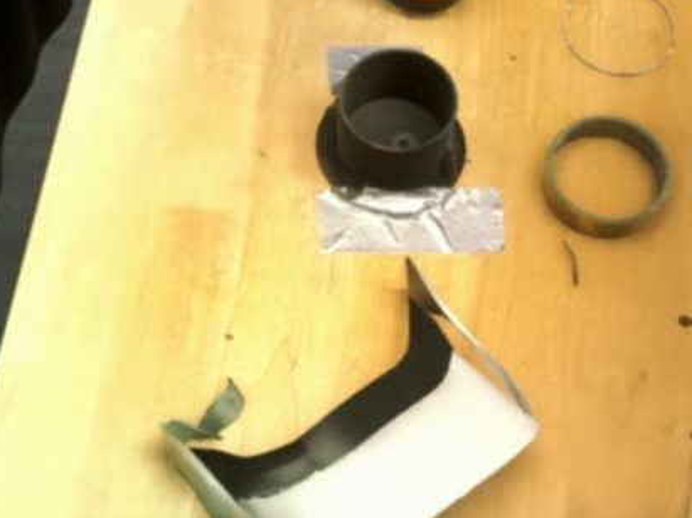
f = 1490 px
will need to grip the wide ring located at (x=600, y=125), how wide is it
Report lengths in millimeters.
Around 81 mm across.

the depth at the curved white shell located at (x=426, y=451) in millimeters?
Close to 872 mm.

